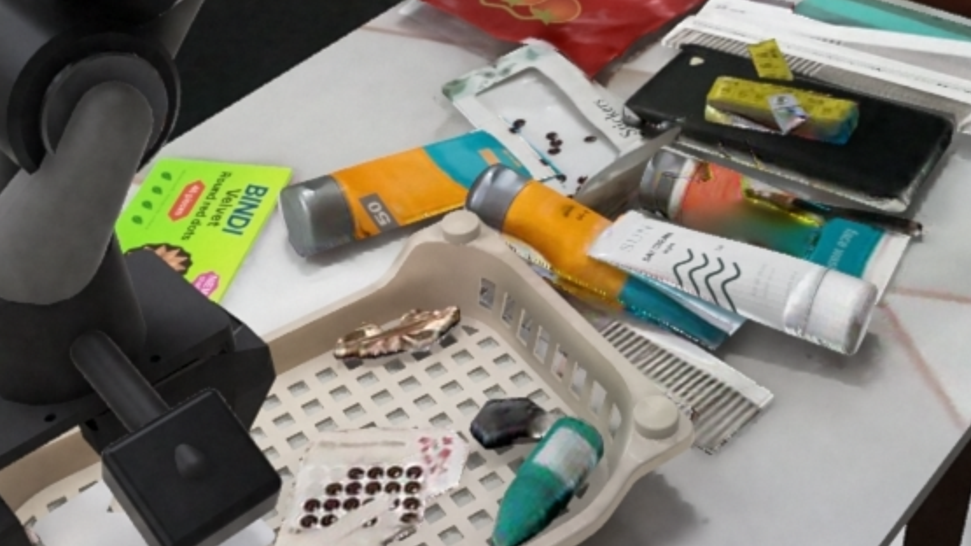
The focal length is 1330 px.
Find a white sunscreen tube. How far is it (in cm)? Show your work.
Pixel: (784, 286)
Edges: (612, 236), (869, 321)
Size in pixels = sqrt((869 - 612)^2 + (321 - 236)^2) = 271 px
Real size: about 12.7 cm
Distance = focal length * real size / size in pixels = 1330 * 12.7 / 271 = 62.3 cm
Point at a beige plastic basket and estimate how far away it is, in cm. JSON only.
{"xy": [427, 280], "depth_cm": 63.3}
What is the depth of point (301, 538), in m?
0.538
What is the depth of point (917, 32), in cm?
80.0
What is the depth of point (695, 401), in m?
0.583
